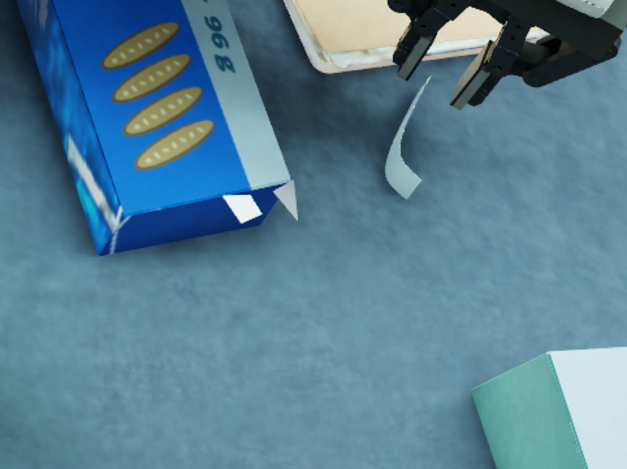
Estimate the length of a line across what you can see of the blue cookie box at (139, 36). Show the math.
Real span ≈ 10.1 cm
Edges: (39, 68), (228, 8)
Span in pixels = √((228 − 39)² + (68 − 8)²) = 198 px
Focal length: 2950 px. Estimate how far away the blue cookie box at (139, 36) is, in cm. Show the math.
Distance from the camera = focal length × real span / span in pixels = 2950 × 10.1 / 198 = 150.5 cm
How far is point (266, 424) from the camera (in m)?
1.42
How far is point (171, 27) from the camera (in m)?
1.48
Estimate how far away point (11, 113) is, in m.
1.46
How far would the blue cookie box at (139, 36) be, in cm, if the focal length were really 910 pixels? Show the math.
Distance from the camera = focal length × real span / span in pixels = 910 × 10.1 / 198 = 46.4 cm
